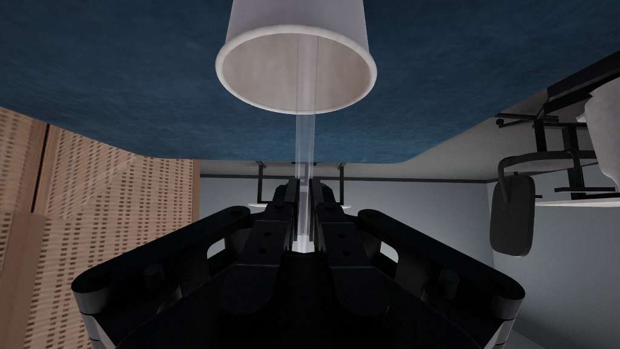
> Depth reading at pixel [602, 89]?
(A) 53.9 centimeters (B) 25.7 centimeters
B
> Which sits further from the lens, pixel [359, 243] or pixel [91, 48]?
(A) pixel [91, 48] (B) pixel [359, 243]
A
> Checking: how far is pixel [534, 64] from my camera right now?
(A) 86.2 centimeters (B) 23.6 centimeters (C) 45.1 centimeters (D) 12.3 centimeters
B
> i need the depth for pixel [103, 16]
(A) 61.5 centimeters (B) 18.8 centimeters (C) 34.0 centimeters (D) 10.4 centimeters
B
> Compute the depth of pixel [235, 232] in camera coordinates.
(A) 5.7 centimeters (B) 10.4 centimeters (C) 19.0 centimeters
B
